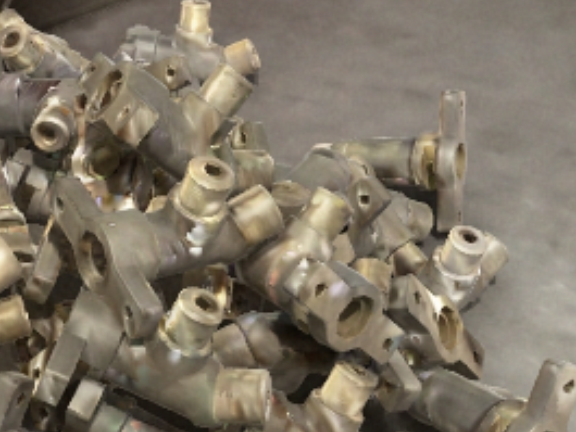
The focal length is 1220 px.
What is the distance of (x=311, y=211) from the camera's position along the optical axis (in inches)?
9.71

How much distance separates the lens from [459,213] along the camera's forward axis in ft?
1.071

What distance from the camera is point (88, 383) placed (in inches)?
8.85

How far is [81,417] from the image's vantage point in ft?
0.731

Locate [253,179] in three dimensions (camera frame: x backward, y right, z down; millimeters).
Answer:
(-254, -7, -8)

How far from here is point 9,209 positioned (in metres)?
0.255

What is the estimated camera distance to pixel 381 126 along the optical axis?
370mm

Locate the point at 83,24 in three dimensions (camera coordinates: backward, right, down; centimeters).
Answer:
(-40.8, -6.9, -6.4)

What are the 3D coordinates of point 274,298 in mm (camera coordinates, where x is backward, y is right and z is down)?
(-244, -3, 16)

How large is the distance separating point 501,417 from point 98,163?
96mm

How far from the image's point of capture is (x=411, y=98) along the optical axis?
384 mm

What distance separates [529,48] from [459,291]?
149 millimetres

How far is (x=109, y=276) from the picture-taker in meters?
0.222

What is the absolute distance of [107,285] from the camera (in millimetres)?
223

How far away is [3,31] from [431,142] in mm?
112
